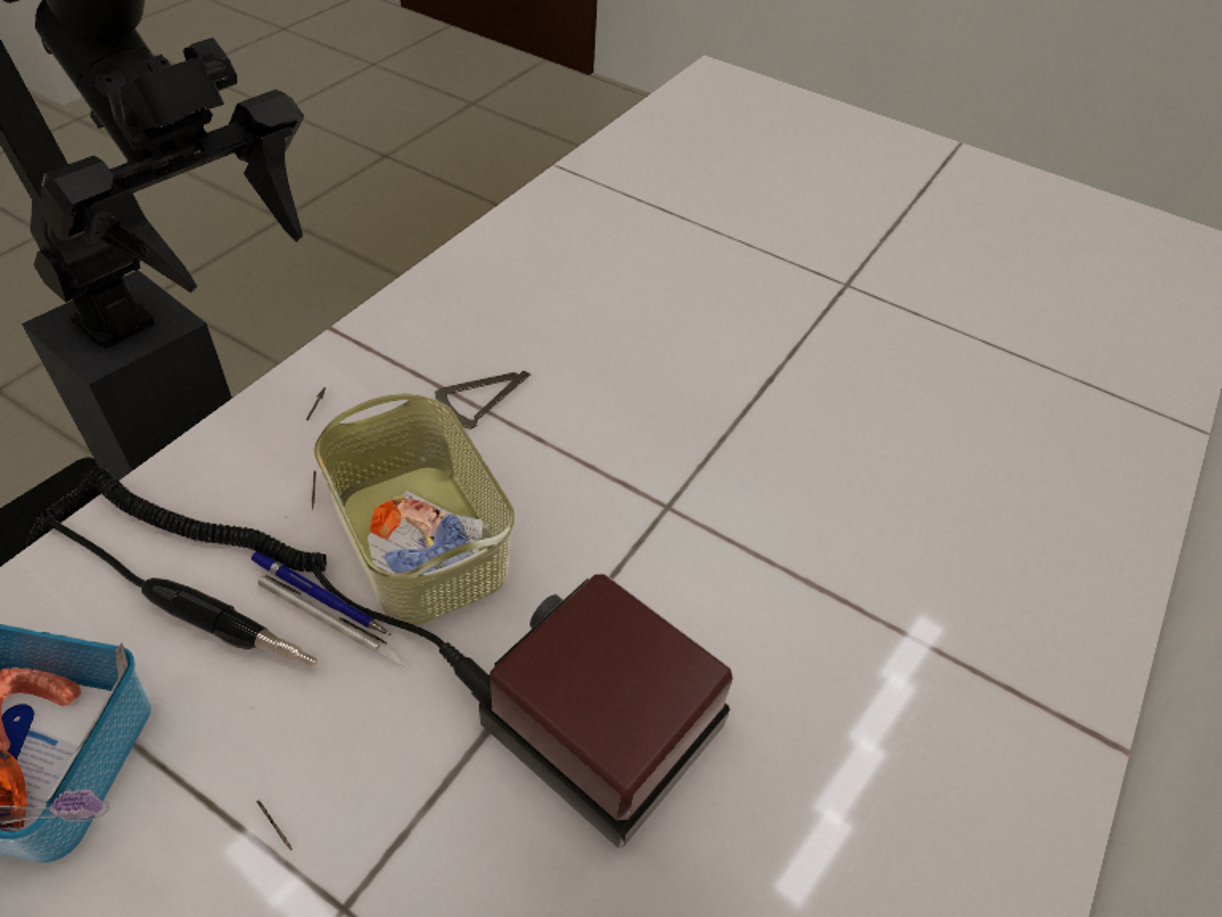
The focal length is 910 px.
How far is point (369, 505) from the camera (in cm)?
86.6
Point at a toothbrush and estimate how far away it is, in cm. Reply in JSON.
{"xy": [83, 803], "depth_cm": 57.0}
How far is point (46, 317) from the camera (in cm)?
101.8
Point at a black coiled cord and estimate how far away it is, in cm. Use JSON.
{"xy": [285, 556], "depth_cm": 80.5}
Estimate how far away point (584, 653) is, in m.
0.675
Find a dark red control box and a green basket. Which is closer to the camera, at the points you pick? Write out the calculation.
Dark red control box: at (648, 718), depth: about 64.4 cm
Green basket: at (350, 464), depth: about 85.8 cm
Comparison: 64.4 < 85.8
Answer: dark red control box
